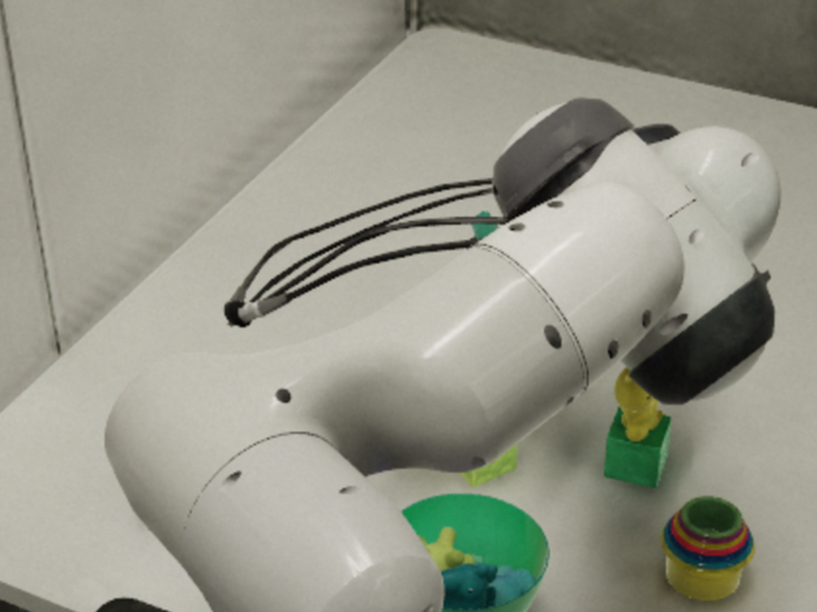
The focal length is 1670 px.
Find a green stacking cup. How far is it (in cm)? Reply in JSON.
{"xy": [711, 508], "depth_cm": 154.8}
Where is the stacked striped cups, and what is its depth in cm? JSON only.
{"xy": [723, 585], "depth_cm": 153.4}
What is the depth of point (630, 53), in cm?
235.1
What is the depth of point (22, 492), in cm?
170.0
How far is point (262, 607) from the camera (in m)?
0.873
